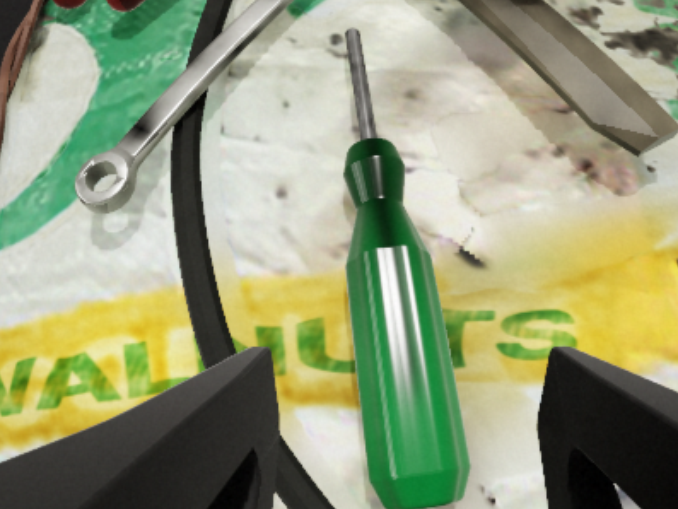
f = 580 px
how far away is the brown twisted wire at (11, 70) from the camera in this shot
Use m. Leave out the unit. 0.201
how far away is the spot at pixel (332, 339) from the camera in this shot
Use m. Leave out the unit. 0.158
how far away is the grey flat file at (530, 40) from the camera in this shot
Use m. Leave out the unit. 0.170
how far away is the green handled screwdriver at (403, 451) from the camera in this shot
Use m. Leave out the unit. 0.124
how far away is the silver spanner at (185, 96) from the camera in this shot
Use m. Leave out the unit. 0.174
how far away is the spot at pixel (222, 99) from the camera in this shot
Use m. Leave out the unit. 0.191
